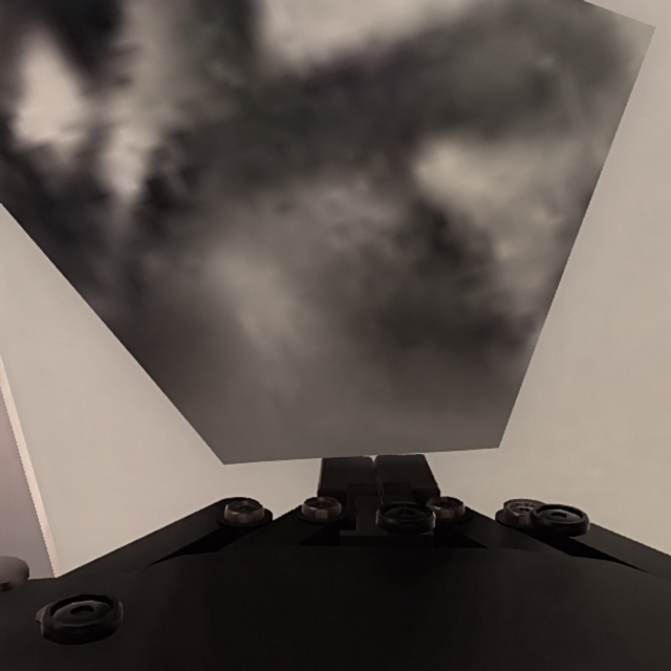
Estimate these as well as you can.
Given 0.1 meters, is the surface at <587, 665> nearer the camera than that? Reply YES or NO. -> YES
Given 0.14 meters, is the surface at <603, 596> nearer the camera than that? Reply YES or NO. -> YES
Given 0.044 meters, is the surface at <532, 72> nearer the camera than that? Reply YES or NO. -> NO
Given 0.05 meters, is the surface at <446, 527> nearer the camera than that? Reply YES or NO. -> NO
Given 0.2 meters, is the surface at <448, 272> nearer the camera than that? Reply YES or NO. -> YES
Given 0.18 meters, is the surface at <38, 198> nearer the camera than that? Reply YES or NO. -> YES
